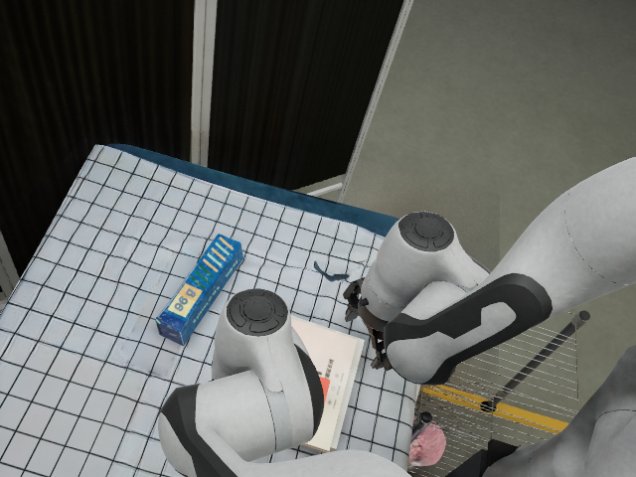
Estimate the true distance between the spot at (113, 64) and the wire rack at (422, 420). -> 0.92 metres
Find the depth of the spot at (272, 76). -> 1.52 metres
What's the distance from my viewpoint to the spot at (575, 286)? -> 0.62 metres
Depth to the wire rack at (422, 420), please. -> 1.22 metres
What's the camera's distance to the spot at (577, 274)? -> 0.61 metres
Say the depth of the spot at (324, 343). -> 1.07 metres
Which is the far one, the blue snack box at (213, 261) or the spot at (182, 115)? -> the spot at (182, 115)
